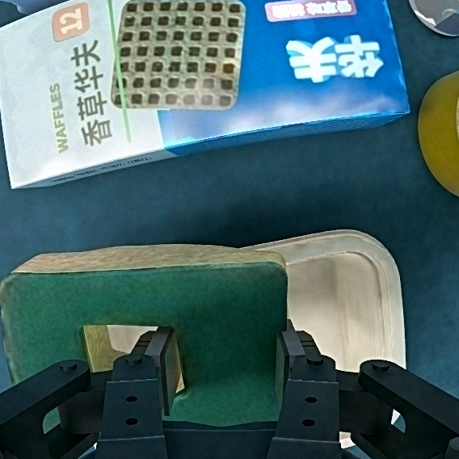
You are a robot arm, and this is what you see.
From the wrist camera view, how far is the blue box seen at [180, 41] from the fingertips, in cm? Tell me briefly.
14.3 cm, roughly.
